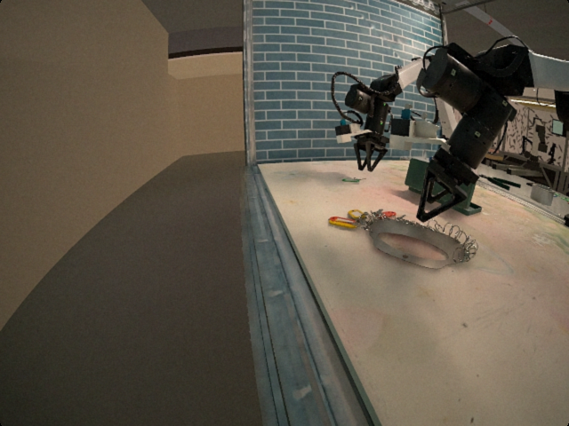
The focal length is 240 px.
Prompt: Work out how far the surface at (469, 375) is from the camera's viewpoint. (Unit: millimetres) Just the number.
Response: 122

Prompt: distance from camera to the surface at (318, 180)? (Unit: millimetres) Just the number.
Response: 661

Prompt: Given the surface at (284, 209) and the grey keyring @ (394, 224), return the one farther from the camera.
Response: surface at (284, 209)

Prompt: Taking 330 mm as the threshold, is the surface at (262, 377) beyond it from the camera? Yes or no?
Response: No

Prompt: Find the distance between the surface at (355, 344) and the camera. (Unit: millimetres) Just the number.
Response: 176

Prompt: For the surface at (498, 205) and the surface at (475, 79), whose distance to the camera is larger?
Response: surface at (498, 205)

